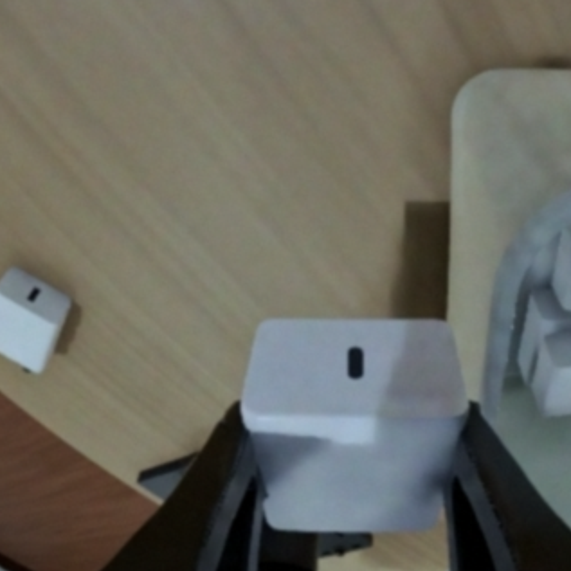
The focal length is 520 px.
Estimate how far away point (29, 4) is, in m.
0.195
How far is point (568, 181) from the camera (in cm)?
11.2
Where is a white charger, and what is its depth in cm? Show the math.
Position in the image: (355, 384)
Edges: (244, 425), (464, 425)
Span in pixels = 464 − 244 = 220 px
Actual span ≈ 3.7 cm
Depth = focal length × actual span / span in pixels = 520 × 3.7 / 220 = 8.7 cm
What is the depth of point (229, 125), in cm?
23.7
